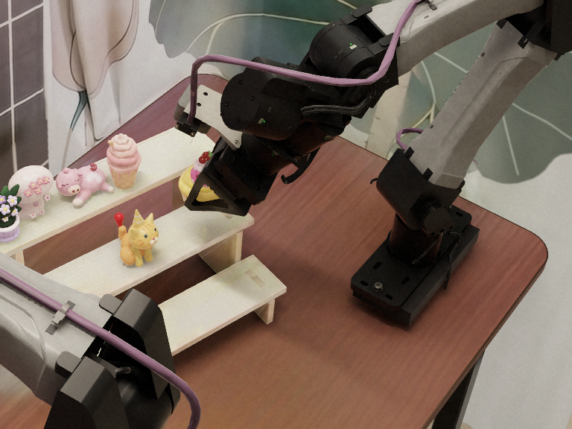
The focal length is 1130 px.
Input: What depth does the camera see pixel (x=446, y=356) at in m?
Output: 1.3 meters
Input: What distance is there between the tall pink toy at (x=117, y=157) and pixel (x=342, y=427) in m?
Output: 0.4 meters
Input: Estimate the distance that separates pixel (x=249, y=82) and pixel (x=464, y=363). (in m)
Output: 0.5 meters
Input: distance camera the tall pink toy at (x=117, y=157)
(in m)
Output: 1.2 meters
